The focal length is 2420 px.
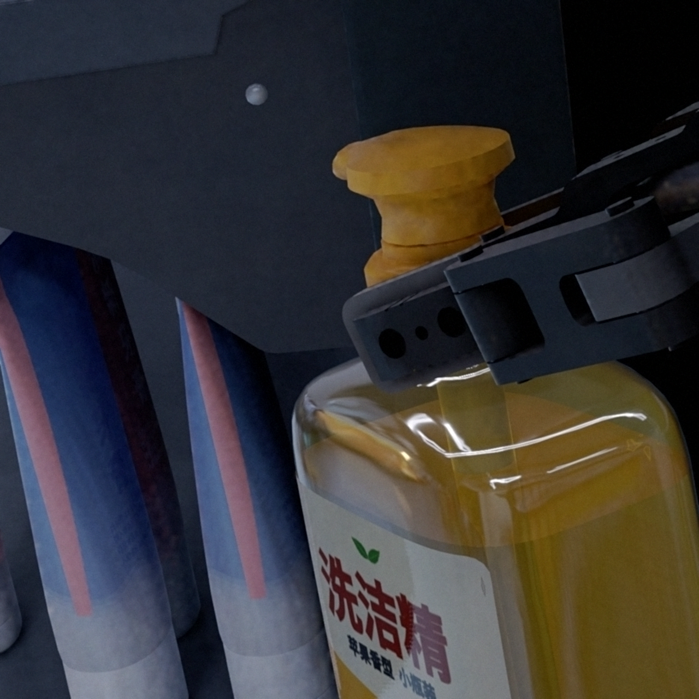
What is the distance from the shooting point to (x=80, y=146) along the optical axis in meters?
0.65

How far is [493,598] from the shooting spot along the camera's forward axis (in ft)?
1.59

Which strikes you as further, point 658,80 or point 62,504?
point 658,80

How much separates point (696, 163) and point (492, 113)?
17.6 cm

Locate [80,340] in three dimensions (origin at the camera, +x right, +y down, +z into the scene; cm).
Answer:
(-8.1, -0.3, 72.6)

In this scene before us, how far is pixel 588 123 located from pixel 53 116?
44.6cm

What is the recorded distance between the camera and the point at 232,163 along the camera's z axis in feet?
2.14

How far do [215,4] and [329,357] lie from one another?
0.39 m

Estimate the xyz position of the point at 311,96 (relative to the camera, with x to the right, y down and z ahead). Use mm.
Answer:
(-10, -67, 645)

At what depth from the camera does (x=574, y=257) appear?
1.385 ft

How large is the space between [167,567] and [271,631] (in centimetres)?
8.3

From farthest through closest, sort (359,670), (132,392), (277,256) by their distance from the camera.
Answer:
(132,392) > (277,256) > (359,670)

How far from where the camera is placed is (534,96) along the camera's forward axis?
61.7cm

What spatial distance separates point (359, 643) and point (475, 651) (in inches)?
2.04

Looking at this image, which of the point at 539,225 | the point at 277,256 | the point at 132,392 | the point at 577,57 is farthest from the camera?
the point at 577,57

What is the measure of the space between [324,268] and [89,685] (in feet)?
0.55

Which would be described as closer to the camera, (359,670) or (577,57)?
(359,670)

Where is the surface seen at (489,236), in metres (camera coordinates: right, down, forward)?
(0.027, -0.022, 0.472)

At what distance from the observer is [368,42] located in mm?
611

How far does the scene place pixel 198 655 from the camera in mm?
805

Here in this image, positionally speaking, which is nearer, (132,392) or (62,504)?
(62,504)

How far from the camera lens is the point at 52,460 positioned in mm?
711

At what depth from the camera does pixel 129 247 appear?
0.66 meters
